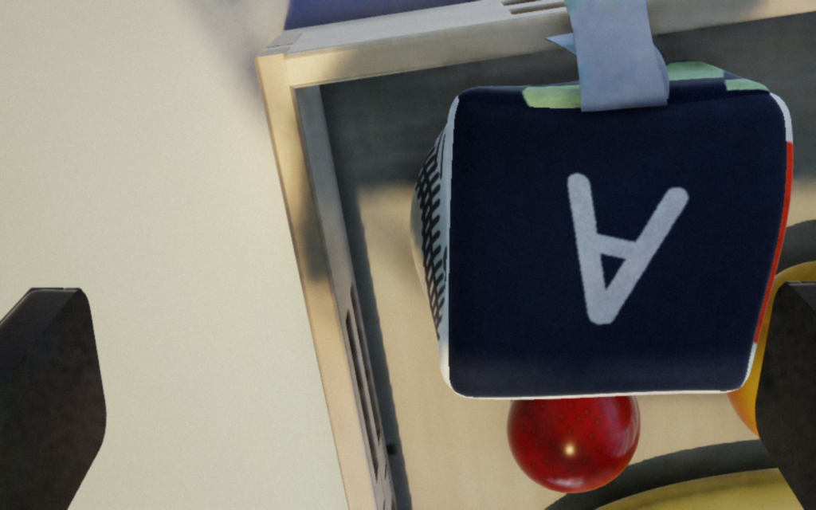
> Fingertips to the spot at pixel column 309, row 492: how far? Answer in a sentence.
The spot at pixel column 309, row 492 lies roughly 22.2 cm from the fingertips.
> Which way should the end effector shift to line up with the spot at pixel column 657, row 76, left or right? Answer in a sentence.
To line up with the spot at pixel column 657, row 76, the gripper must shift right.
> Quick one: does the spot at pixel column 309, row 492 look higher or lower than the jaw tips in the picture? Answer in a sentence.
In the picture, the spot at pixel column 309, row 492 appears lower than the jaw tips.
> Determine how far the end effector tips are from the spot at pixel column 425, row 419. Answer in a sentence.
Right now, the spot at pixel column 425, row 419 is 19.1 cm from the gripper tips.
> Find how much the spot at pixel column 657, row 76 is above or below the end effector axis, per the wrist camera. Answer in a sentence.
The gripper's vertical error to the spot at pixel column 657, row 76, expressed in its own frame, is 1.8 cm up.
